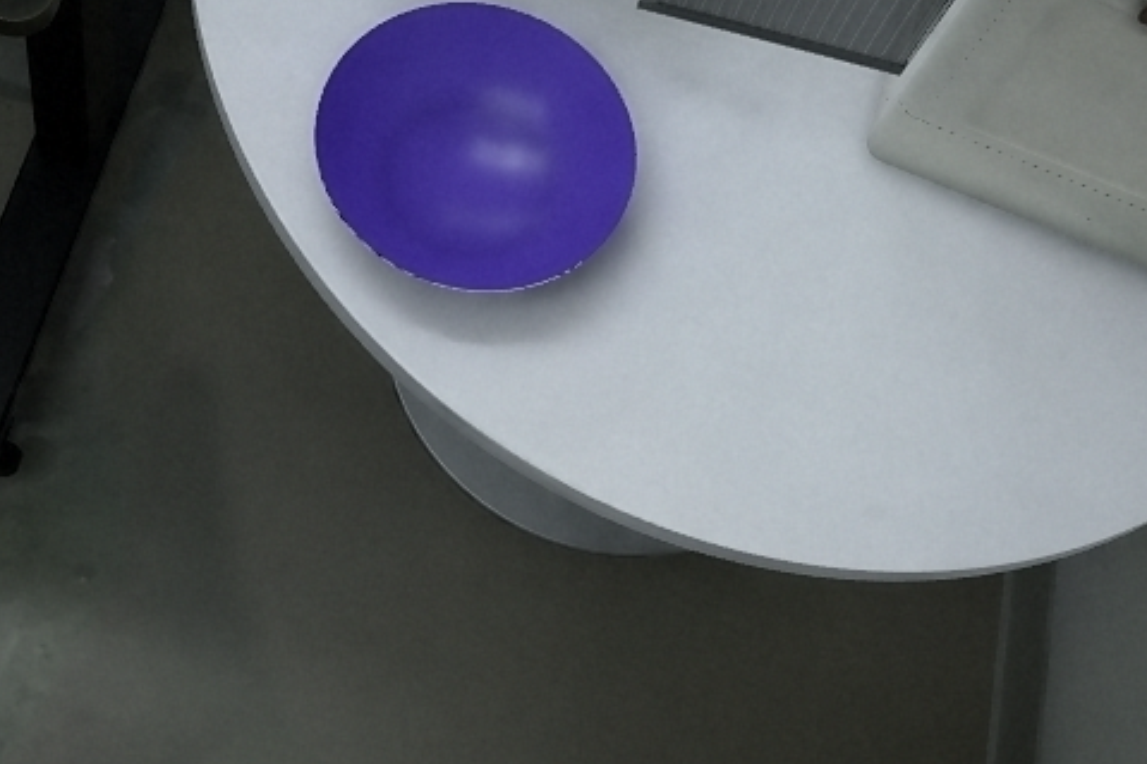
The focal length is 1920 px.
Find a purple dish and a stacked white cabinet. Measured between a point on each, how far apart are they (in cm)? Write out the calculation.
Purple dish: pixel (496, 135), depth ≈ 125.2 cm
Stacked white cabinet: pixel (992, 70), depth ≈ 120.6 cm
Gap across the image ≈ 32.0 cm
Depth gap = 125.2 - 120.6 = 4.6 cm
Total distance = √(gap across the image² + depth gap²) = √(32.0² + 4.6²) = 32.3 cm
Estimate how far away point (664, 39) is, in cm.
132.4
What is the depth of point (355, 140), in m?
1.200
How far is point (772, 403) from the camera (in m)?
1.229
